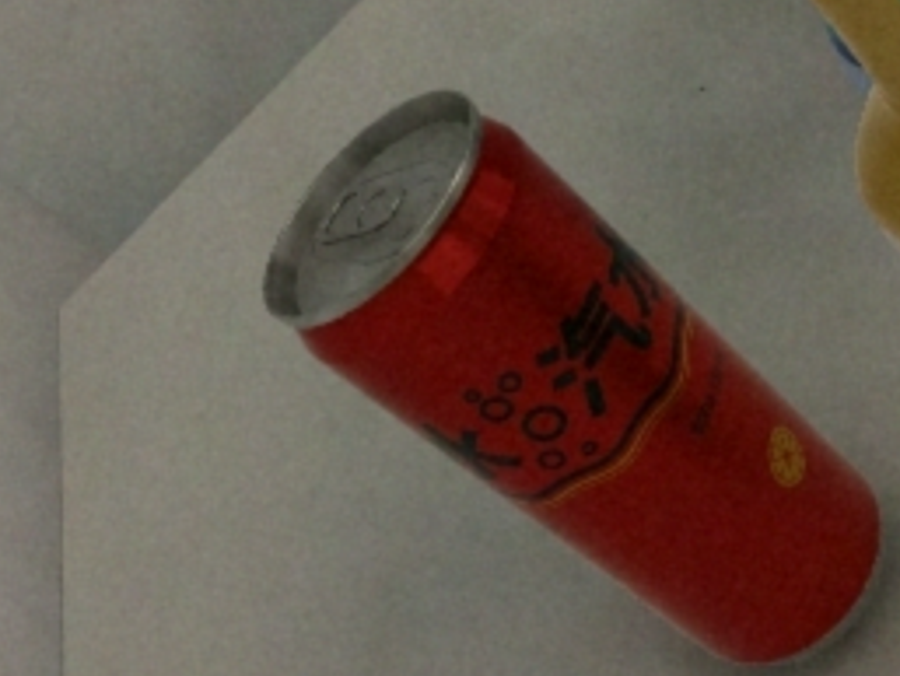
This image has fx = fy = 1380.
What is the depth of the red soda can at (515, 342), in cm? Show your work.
Physical size: about 15.0 cm
Edge pixels: (329, 162), (829, 644)
Size in pixels = sqrt((829 - 329)^2 + (644 - 162)^2) = 694 px
Distance = focal length * physical size / size in pixels = 1380 * 15.0 / 694 = 29.8 cm
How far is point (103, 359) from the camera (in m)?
0.728
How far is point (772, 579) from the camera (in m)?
0.296
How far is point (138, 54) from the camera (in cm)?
92.3
